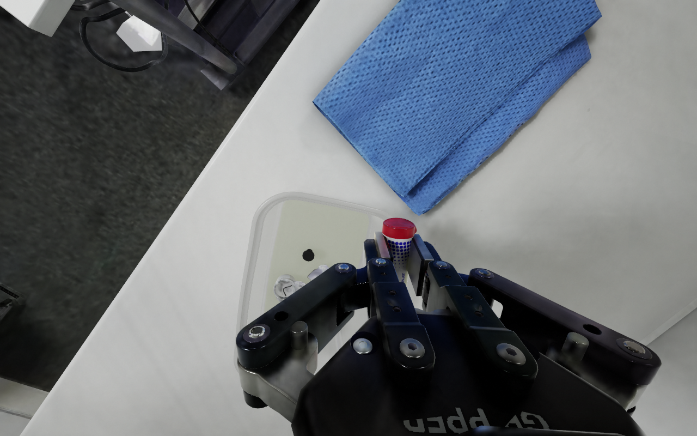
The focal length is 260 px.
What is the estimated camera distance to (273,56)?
0.943 meters

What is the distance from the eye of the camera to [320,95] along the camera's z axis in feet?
0.607

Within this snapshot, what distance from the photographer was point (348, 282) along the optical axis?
0.110 m

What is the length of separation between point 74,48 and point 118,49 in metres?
0.133

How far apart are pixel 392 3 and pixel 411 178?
12.6 centimetres

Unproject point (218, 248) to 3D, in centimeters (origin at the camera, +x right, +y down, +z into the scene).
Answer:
(-11.6, 2.7, 23.0)

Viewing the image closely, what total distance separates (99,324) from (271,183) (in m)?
0.212

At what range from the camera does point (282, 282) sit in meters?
0.238

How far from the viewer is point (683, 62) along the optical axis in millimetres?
229

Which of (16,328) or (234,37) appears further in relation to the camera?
(16,328)

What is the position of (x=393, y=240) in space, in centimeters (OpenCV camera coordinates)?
(2.6, 1.3, 15.2)

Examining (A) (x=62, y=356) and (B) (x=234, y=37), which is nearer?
(B) (x=234, y=37)

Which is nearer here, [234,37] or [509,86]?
[509,86]

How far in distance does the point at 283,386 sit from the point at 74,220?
146.4 centimetres

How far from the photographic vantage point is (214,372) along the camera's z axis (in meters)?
0.279

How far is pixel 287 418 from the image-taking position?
7.2cm

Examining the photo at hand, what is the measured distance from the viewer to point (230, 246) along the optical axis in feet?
0.758
